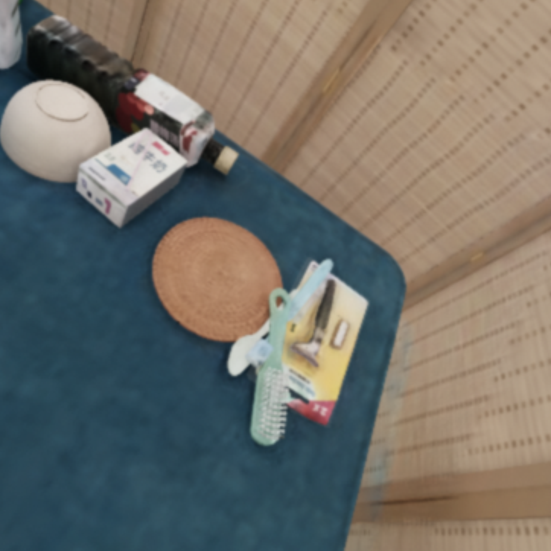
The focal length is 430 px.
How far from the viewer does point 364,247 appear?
2.078 ft

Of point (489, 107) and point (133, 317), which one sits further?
point (489, 107)

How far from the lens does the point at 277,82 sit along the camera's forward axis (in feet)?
3.42

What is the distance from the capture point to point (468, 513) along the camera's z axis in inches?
30.34

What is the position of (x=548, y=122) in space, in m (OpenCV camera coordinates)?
(0.480, -0.273, 0.832)

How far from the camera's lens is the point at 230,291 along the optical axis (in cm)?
47.5

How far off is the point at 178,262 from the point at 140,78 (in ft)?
0.73

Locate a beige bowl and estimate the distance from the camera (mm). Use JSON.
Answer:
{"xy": [64, 119], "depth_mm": 410}

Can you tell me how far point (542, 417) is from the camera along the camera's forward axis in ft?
2.44

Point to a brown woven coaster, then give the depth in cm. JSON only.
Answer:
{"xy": [206, 274], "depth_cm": 47.0}

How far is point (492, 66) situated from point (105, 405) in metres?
0.86

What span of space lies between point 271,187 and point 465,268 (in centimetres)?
62.2

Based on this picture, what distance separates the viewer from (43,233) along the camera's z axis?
40.3cm

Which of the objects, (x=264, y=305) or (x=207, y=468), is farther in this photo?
(x=264, y=305)

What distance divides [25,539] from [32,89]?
404mm

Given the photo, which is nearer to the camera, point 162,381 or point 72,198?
point 162,381

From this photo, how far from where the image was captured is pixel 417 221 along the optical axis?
3.479ft

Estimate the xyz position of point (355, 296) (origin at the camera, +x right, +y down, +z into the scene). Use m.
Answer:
(0.099, 0.027, 0.570)

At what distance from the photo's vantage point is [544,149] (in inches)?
33.78
